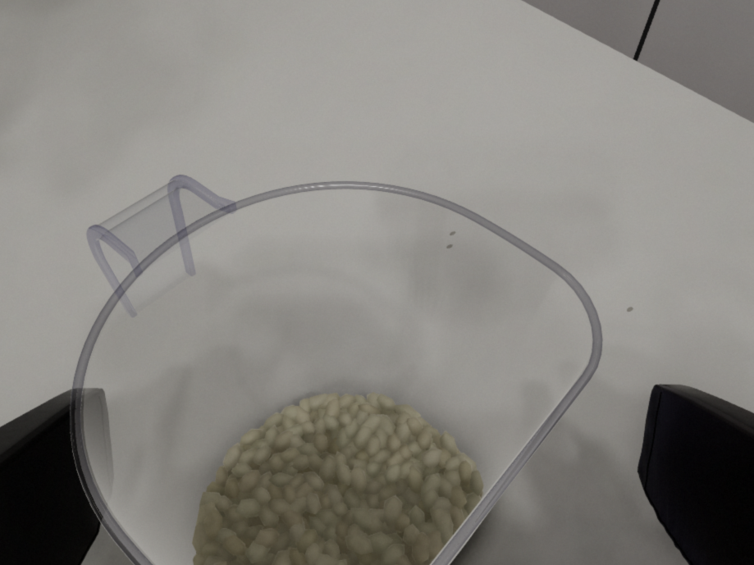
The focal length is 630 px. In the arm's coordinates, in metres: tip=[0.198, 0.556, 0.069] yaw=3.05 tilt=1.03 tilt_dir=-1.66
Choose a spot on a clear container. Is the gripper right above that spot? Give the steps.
Clear container: at (350, 321)
Where the gripper would land: (372, 471)
Error right in the picture ≈ -0.005 m
Error up in the picture ≈ 0.021 m
Picture right, in the arm's axes = (cos(yaw), sin(yaw)) = (cos(3.05), sin(3.05)) = (-0.996, 0.091)
Picture up, in the arm's axes = (-sin(yaw), cos(yaw)) = (-0.091, -0.996)
Move = error right * picture right + error up * picture up = -0.005 * (-0.996, 0.091) + 0.021 * (-0.091, -0.996) = (0.003, -0.021) m
Target = tip + move = (0.198, 0.556) + (0.003, -0.021) = (0.201, 0.535) m
Distance to move = sqrt(0.003^2 + (-0.021)^2) = 0.021 m
Lined up (within 0.02 m)? 0.021 >= 0.02, so no
